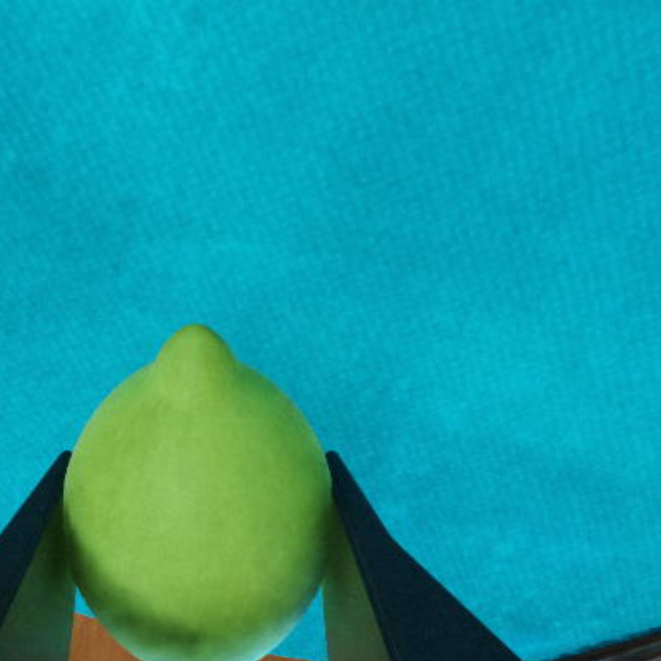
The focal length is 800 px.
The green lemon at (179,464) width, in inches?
roughly 1.8 inches
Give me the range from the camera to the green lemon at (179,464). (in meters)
Looks like 0.115 meters.
